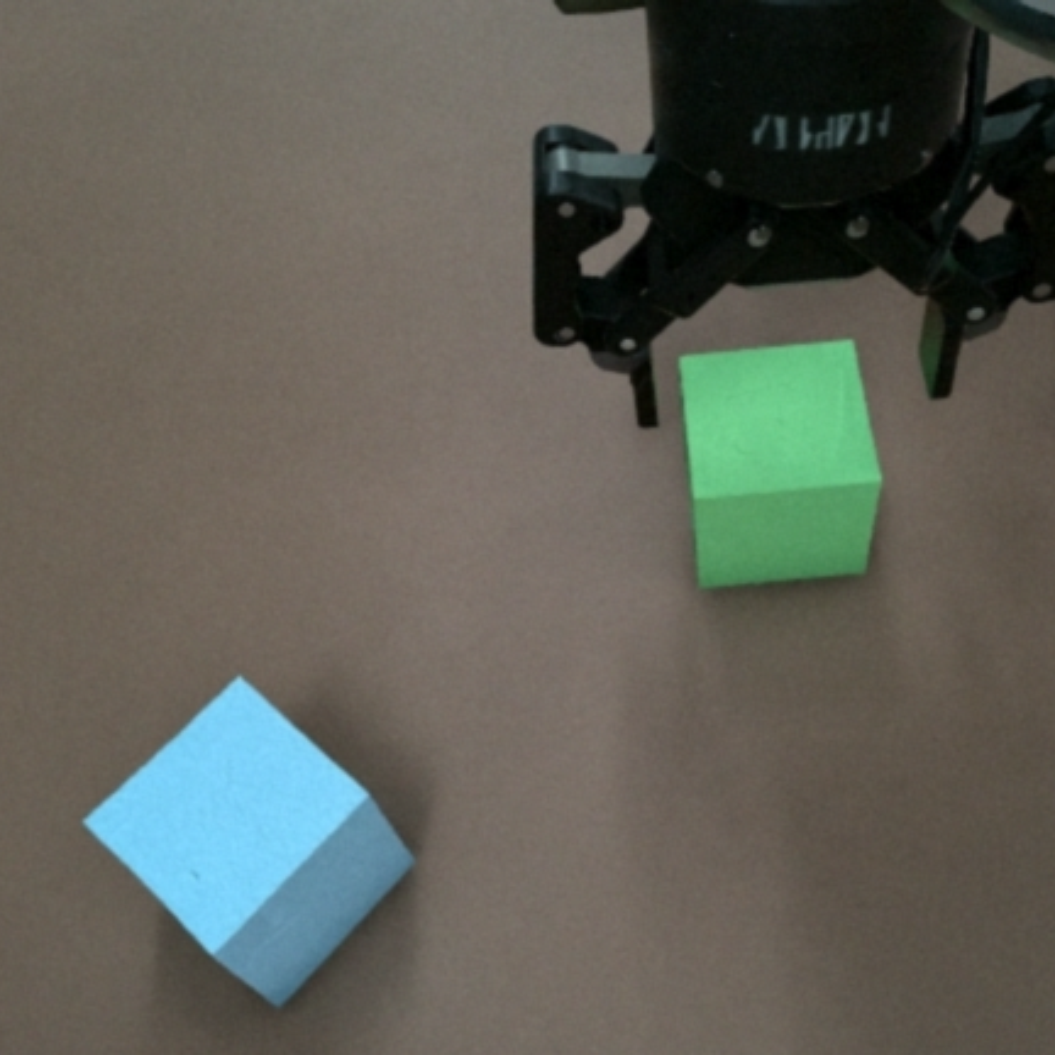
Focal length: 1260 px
Prompt: Estimate the actual length of the light blue block at (272, 846). Roughly is fine.
Response: 8 centimeters

Prompt: Looking at the green block at (777, 496), how wide is it? Roughly is fine.
Response: 6 centimeters

